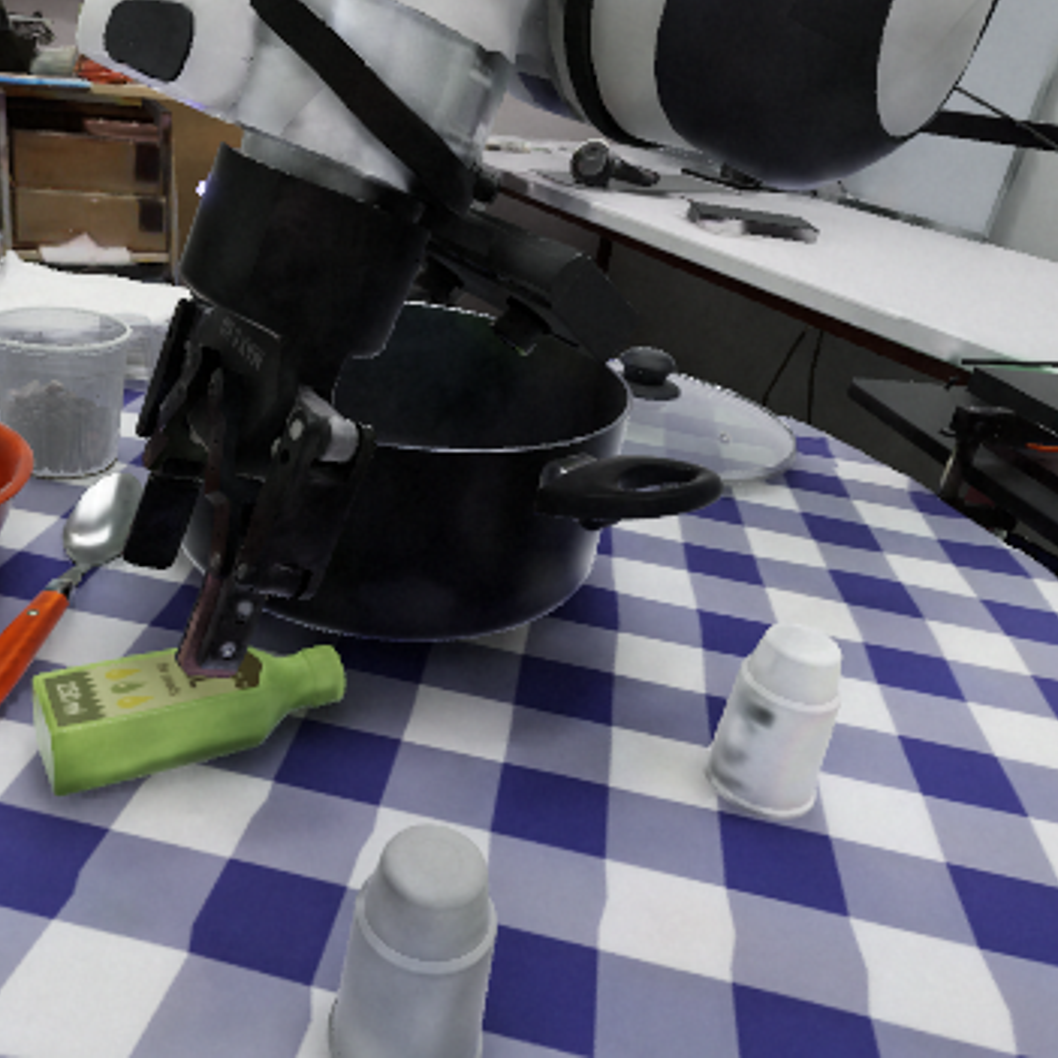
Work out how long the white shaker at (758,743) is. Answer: 7.9 cm
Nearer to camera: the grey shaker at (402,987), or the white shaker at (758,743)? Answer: the grey shaker
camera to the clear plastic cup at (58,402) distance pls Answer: 56.2 cm
